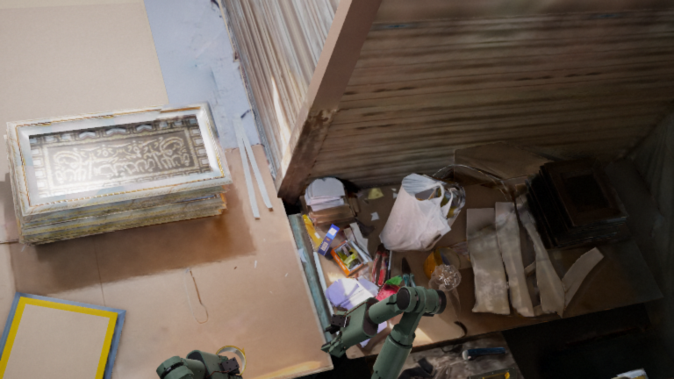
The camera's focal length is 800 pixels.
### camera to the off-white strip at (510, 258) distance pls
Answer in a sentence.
From the lens, the off-white strip at (510, 258) is about 2.52 m away.

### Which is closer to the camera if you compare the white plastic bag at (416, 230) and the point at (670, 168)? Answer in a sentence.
Between the white plastic bag at (416, 230) and the point at (670, 168), the one that comes first in depth is the white plastic bag at (416, 230).

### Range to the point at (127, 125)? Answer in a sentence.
The camera sees the point at (127, 125) at a depth of 2.17 m.

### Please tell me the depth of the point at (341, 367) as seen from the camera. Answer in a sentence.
Seen from the camera, the point at (341, 367) lies at a depth of 2.57 m.

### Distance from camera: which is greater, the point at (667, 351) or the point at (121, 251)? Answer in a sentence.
Checking the point at (667, 351) against the point at (121, 251), the farther from the camera turns out to be the point at (667, 351).

